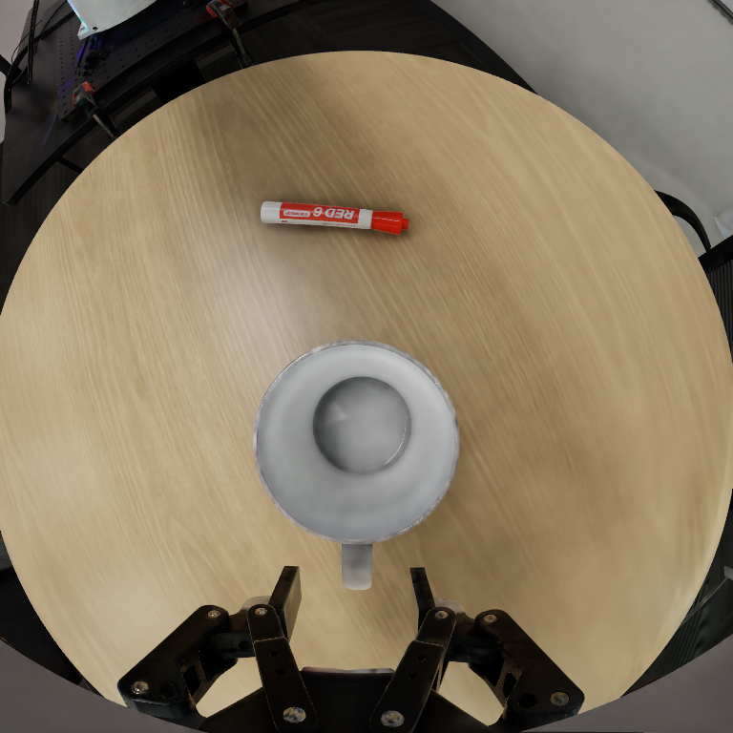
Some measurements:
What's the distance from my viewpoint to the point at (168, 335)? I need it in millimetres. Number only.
282
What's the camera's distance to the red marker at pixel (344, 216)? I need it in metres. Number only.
0.271
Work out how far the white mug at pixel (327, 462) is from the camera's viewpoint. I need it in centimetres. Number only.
25.7
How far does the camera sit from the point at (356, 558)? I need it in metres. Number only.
0.159
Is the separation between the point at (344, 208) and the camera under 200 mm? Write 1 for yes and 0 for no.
0
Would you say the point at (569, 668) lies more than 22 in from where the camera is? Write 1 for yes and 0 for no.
0
